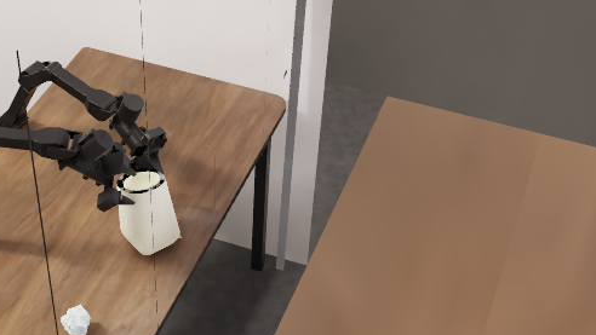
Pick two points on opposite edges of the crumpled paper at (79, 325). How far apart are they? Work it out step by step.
Actual size ~ 7.4 cm
Edges: (68, 309), (85, 334)
Size in the image = sqrt((85 - 68)**2 + (334 - 309)**2) = 30 px
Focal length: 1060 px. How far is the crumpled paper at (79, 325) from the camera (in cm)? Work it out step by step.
Distance from the camera = focal length * actual size / size in the image = 1060 * 7.4 / 30 = 261.5 cm
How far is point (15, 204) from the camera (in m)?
2.973
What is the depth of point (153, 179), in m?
2.752
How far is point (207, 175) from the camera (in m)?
3.072
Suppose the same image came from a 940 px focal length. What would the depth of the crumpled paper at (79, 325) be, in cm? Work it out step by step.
Distance from the camera = focal length * actual size / size in the image = 940 * 7.4 / 30 = 231.9 cm
